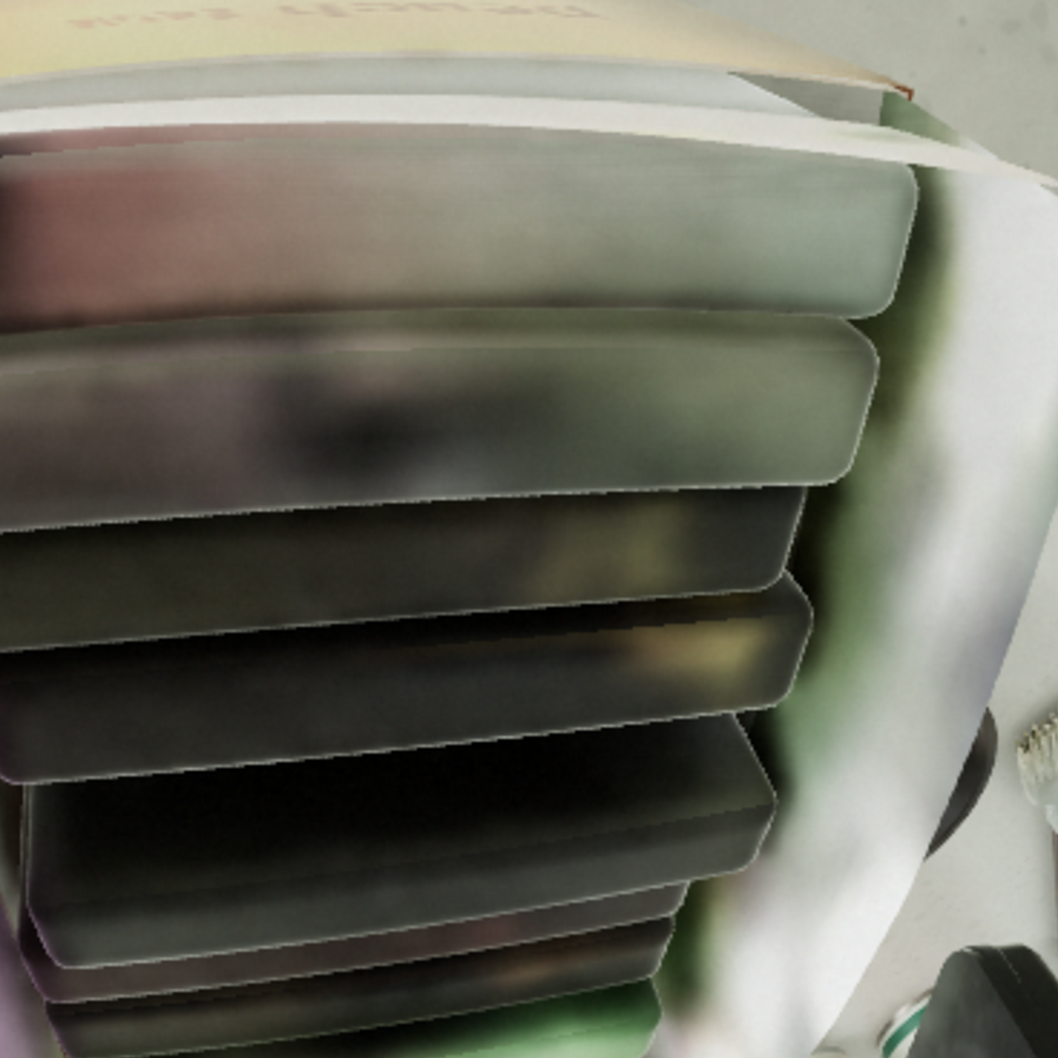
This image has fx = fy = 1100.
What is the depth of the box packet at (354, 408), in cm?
7.5
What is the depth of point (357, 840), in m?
0.101
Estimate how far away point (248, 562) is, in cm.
8.2
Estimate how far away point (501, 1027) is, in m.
0.129
